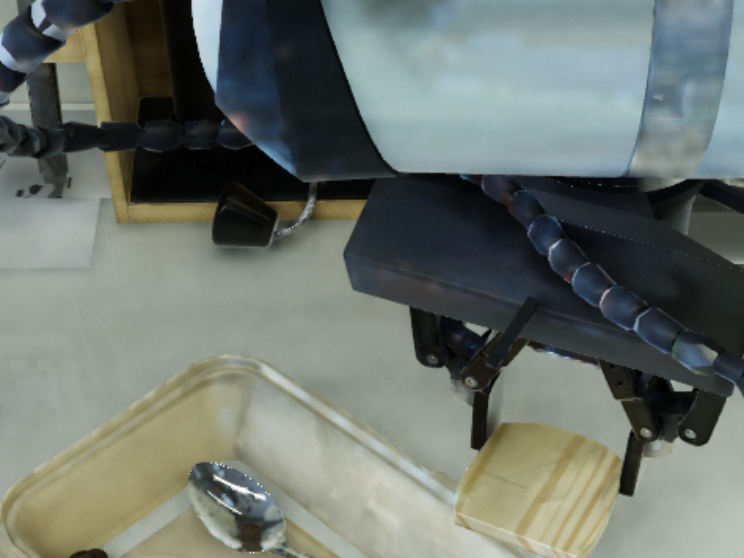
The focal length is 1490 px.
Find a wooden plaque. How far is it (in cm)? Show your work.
Location: (540, 506)
Opposite edges: (470, 462), (610, 513)
Size in the image = sqrt((610 - 470)^2 + (513 - 462)^2) = 149 px
Actual size ≈ 6.5 cm
Depth = focal length * actual size / size in the image = 1490 * 6.5 / 149 = 65.0 cm
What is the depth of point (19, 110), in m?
0.93
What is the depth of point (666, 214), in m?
0.53
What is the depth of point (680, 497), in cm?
75.6
